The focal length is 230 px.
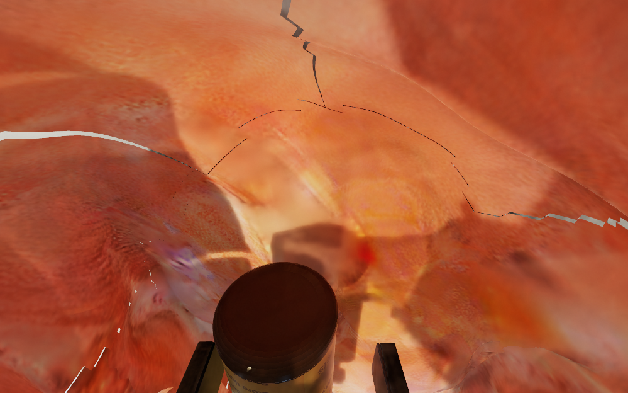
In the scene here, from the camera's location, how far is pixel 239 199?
0.117 meters

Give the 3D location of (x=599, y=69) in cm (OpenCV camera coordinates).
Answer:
(3.0, -1.3, 2.5)

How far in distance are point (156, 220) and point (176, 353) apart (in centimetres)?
8.3

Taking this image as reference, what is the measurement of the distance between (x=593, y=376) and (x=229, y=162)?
143 millimetres

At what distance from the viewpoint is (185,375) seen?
0.083m

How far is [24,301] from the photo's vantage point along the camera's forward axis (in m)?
0.082

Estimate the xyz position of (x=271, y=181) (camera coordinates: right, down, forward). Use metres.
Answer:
(-0.020, -0.007, 0.108)

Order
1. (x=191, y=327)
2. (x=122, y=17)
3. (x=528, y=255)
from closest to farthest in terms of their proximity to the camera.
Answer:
(x=122, y=17), (x=528, y=255), (x=191, y=327)

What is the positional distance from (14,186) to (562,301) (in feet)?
0.596

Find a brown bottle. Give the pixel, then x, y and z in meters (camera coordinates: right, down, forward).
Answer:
(300, 313), at (-0.005, 0.045, 0.089)

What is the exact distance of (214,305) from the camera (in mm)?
160

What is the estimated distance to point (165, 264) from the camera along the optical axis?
6.07 inches

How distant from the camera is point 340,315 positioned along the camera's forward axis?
0.431 ft

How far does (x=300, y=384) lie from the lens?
0.263 ft

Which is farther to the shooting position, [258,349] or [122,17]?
[258,349]

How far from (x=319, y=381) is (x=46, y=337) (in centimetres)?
10.2

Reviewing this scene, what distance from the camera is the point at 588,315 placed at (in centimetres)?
6.5

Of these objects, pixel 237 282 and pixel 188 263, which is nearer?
pixel 237 282
